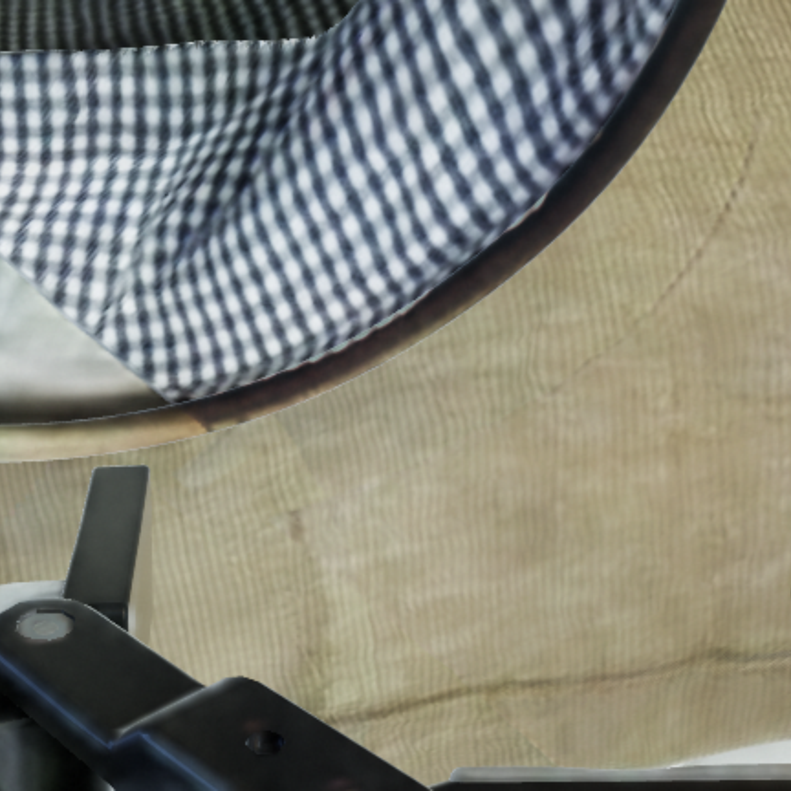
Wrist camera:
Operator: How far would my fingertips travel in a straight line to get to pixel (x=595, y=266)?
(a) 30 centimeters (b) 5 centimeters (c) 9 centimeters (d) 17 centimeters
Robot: a
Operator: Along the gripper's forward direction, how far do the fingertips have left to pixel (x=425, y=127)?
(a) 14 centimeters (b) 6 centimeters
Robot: a
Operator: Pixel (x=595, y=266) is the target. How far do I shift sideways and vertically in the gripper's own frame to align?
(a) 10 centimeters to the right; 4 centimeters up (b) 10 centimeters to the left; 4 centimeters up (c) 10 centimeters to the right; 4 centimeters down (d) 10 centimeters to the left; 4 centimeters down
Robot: c
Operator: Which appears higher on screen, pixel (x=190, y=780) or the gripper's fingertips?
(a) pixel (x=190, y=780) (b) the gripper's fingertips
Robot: b
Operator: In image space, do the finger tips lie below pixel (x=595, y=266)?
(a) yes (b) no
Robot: a
